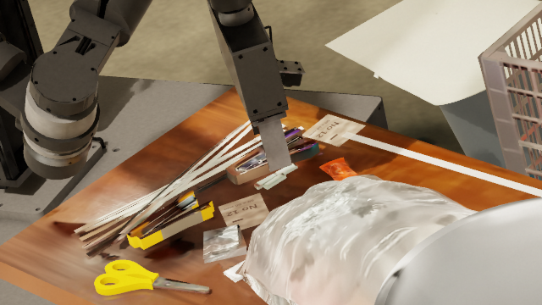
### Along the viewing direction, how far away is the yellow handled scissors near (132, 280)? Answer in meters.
roughly 2.01 meters

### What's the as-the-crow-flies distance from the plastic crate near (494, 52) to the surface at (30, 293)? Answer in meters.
roughly 0.68 meters

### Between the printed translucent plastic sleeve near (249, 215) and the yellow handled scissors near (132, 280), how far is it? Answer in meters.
roughly 0.16 meters

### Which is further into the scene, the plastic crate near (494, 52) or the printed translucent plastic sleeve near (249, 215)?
the plastic crate

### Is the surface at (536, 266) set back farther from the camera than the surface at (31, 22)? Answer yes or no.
no

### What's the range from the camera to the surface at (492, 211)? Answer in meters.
roughly 1.79 meters

